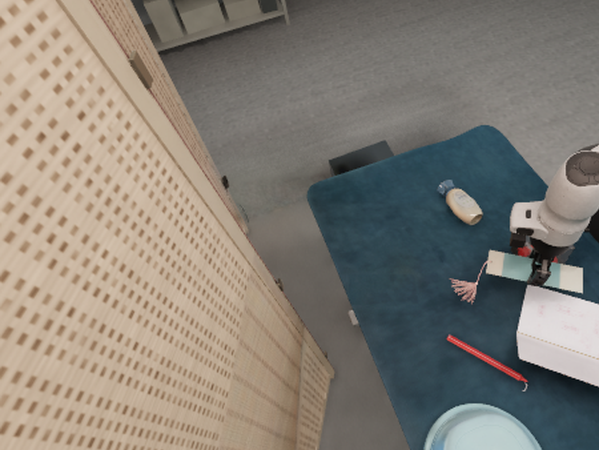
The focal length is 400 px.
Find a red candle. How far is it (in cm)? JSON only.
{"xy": [467, 348], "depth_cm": 96.2}
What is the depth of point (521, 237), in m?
0.80
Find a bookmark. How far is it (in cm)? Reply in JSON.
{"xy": [523, 265], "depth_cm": 94.4}
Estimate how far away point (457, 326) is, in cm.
100.9
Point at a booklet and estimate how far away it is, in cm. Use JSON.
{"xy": [566, 336], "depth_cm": 96.0}
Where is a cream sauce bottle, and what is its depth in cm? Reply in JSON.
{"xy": [465, 212], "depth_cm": 115.0}
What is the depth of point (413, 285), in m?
1.09
